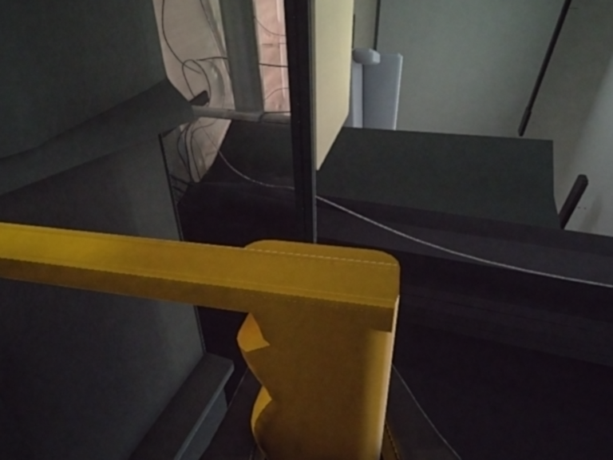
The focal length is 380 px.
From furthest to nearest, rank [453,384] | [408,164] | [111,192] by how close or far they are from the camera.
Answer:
[408,164], [453,384], [111,192]

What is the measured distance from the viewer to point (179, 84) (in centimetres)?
172.4

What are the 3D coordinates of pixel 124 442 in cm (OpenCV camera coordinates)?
(-6.6, 7.6, 13.6)

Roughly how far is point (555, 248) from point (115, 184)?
161.6 centimetres

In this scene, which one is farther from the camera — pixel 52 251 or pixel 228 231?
pixel 228 231

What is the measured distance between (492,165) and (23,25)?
1988 mm

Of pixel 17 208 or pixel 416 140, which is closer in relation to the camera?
pixel 17 208

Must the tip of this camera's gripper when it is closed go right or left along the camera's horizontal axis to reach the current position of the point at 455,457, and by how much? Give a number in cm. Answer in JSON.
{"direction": "right", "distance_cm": 2.1}

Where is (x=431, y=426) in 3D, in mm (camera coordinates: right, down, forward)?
(22, 35, 67)

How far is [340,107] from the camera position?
1.620 meters

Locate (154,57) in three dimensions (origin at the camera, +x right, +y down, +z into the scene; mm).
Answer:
(-46, -52, 114)

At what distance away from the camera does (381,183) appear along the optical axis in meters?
1.856

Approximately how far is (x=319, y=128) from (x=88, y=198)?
50.46 inches

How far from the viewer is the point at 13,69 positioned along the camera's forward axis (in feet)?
0.234

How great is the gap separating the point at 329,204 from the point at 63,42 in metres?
1.508

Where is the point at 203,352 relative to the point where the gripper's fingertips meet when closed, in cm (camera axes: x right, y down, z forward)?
(-5.2, 2.5, 8.2)

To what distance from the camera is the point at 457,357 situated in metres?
1.270

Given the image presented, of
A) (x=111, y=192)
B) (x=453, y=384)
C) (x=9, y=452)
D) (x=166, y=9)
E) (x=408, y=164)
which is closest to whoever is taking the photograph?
(x=9, y=452)

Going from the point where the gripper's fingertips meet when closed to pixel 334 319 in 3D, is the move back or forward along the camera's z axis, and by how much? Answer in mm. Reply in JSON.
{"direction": "back", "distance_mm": 53}

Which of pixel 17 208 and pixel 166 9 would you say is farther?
pixel 166 9

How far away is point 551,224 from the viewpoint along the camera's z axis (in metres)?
1.573

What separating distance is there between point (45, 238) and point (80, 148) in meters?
0.032

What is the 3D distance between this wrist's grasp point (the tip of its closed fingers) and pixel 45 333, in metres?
0.072

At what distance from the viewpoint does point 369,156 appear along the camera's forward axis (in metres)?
1.951

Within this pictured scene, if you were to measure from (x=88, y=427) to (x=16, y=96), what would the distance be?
10.0cm

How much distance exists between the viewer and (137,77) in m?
0.107

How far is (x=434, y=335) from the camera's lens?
1307mm
